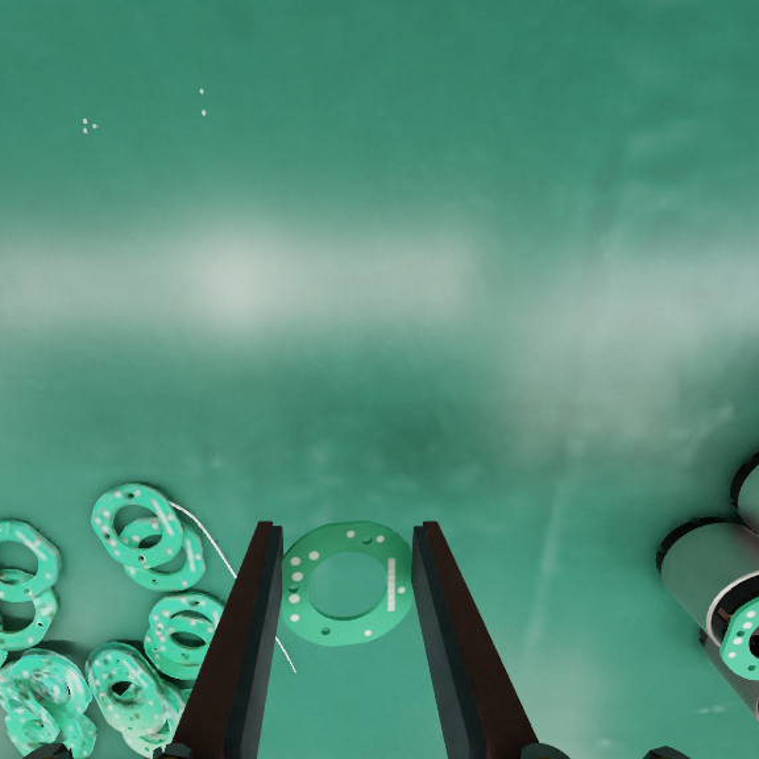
The gripper tips — how far from the silver copper-wound stator at pixel <733, 568>? Report lengths in centimeters.
=> 15.9cm
how far till the fingertips are even with the loose green ring board at pixel <50, 734>
Report lengths in centimeters.
=> 5.3cm
Quick one: lateral offset from the jaws to the loose green ring board at pixel <50, 734>? Report lengths in centimeters.
=> 15.6cm left
